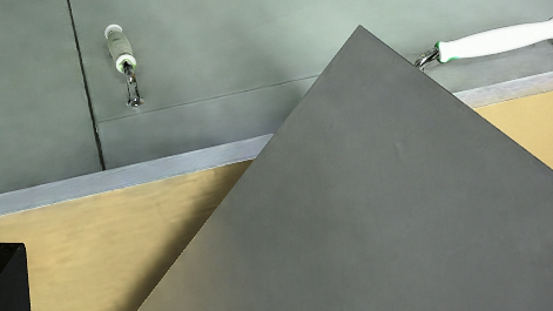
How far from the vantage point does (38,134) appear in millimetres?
636

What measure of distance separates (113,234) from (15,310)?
39.9 cm

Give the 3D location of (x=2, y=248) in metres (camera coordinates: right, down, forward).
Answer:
(-0.038, 0.013, 0.115)

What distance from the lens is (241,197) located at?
1.479 feet

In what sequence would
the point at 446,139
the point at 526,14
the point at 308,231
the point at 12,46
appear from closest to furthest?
the point at 446,139 → the point at 308,231 → the point at 526,14 → the point at 12,46

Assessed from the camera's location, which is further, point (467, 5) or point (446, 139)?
point (467, 5)

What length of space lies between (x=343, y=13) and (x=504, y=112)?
0.306 meters

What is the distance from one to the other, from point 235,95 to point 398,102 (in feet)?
0.963

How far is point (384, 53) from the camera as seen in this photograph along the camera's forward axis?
1.344 feet

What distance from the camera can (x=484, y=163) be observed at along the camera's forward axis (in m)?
0.314

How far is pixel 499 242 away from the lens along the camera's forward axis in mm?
288

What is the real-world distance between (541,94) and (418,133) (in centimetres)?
22.9

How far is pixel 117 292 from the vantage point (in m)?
0.526

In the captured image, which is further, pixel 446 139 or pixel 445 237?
pixel 446 139

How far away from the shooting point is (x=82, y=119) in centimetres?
65.4

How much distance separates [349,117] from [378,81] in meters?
0.022

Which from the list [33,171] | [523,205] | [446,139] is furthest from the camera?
[33,171]

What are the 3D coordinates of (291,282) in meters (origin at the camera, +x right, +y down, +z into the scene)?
(0.007, 0.057, 0.373)

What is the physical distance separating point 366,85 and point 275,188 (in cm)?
7.1

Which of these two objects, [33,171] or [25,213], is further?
[33,171]

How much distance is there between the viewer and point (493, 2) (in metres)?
0.798

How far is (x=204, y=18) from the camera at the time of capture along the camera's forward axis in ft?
2.822

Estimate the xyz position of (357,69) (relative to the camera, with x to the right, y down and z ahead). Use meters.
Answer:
(0.041, -0.043, 0.422)
